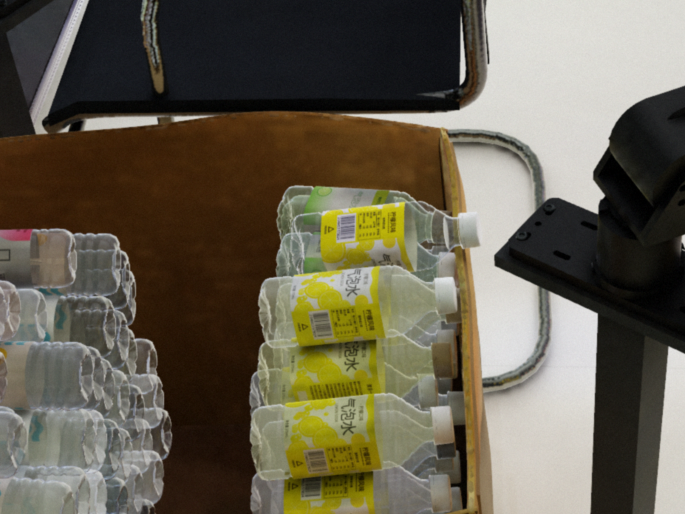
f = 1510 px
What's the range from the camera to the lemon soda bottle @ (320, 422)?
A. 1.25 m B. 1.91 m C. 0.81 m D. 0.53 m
A
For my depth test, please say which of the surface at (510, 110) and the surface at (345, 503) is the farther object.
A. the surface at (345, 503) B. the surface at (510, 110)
B
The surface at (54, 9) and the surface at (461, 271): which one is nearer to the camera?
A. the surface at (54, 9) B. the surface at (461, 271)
B
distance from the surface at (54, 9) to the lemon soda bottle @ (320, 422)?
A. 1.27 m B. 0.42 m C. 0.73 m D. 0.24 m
A
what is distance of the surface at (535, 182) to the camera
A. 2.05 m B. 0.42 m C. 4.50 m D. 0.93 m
A
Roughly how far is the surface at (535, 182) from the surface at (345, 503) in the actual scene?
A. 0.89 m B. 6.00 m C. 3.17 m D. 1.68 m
A
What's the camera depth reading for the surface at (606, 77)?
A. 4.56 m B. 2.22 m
B
